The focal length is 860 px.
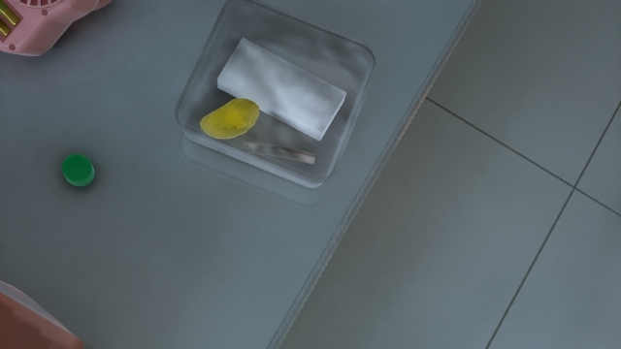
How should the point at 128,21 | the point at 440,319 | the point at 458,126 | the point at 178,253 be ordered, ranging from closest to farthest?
the point at 178,253 < the point at 128,21 < the point at 440,319 < the point at 458,126

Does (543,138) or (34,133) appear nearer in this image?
(34,133)

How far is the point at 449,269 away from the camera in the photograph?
3.481 ft

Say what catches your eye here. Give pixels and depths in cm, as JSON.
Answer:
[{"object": "small green cap", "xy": [76, 164], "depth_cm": 62.8}]

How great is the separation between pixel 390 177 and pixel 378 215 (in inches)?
2.08

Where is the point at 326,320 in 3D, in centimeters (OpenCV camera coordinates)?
(1.9, 17.4, 102.6)

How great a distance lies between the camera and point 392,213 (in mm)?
1076

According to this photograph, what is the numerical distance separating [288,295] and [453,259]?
489 mm

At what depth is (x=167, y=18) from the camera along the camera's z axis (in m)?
0.68

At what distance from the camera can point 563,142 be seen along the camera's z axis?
1.13m

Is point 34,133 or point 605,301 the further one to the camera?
point 605,301

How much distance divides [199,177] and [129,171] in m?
0.05

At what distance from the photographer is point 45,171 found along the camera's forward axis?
62.7cm

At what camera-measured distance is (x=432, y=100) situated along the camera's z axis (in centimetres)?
113.0

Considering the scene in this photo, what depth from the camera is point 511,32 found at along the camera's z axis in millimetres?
1174

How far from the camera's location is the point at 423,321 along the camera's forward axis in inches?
40.84

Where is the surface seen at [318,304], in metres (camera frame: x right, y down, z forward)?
(0.010, 0.157, 1.031)

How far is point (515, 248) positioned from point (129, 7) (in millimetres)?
610
